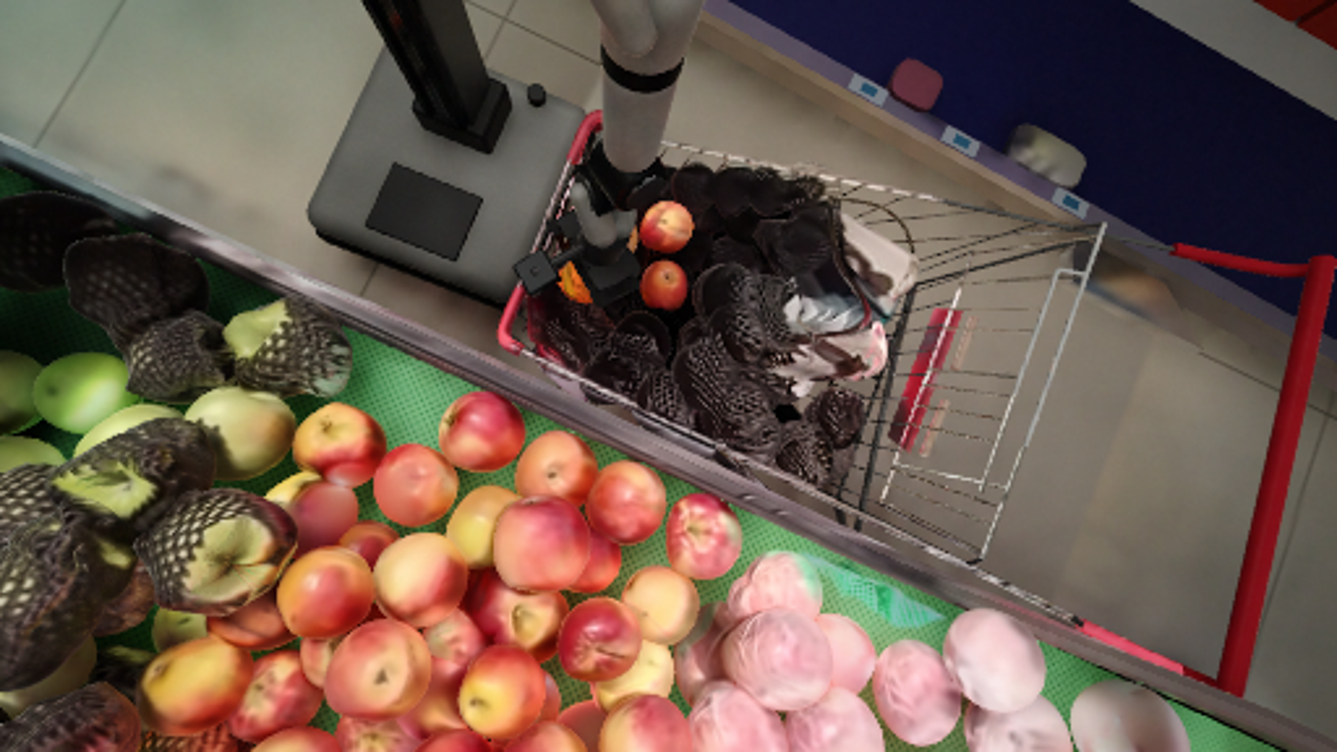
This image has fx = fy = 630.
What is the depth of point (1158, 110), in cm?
157.3
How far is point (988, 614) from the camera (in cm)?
57.4
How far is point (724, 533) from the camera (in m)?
0.577
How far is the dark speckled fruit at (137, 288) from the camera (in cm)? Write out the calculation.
Real span ≈ 7.8 cm
Opposite edges: (110, 237), (155, 323)
Span in the image = √((155 − 110)² + (323 − 237)²) = 97 px
Distance from the camera = focal length × real span ÷ span in the image = 630 × 7.8 ÷ 97 = 50.7 cm
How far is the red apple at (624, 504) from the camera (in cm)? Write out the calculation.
Real span ≈ 7.4 cm
Opposite edges: (608, 538), (644, 466)
Span in the image = √((644 − 608)² + (538 − 466)²) = 80 px
Distance from the camera = focal length × real span ÷ span in the image = 630 × 7.4 ÷ 80 = 58.3 cm
